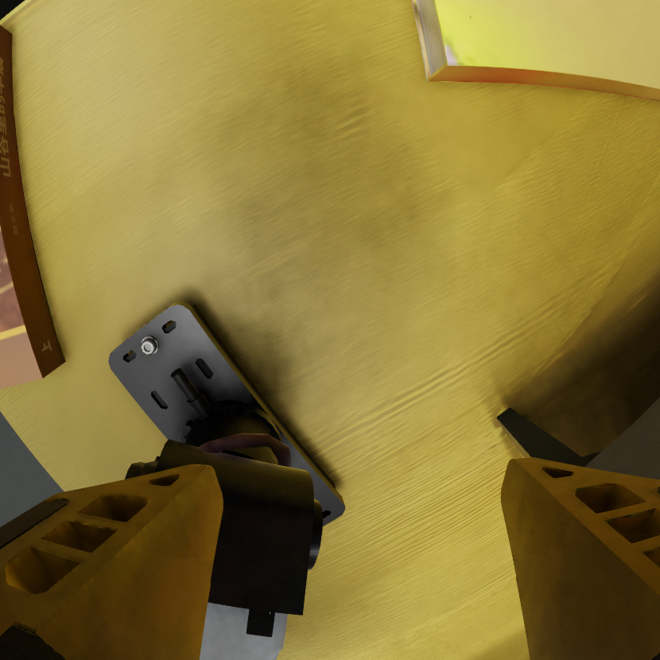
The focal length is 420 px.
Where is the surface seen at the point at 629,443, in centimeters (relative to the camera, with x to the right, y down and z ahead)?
(18.7, 7.3, 21.2)

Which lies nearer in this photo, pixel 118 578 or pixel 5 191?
pixel 118 578

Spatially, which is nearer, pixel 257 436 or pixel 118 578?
pixel 118 578

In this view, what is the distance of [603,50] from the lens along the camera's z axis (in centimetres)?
23.0

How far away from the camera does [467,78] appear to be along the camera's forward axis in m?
0.26

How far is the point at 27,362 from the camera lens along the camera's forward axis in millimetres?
235

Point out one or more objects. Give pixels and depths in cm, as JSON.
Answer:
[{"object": "cream book", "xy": [524, 7], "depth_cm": 21.6}]

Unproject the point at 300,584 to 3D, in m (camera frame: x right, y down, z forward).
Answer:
(-0.013, 0.099, 0.144)

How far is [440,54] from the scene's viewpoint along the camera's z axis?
0.23m

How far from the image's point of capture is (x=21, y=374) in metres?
0.24

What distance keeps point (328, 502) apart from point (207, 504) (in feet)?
0.77

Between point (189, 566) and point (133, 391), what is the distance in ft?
0.70

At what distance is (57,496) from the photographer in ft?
0.22

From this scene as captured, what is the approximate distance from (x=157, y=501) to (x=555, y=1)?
1.224ft

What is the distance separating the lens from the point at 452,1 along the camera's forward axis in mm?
212

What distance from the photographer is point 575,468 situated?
0.243ft

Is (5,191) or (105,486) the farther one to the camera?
(5,191)

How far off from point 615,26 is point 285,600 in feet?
1.45
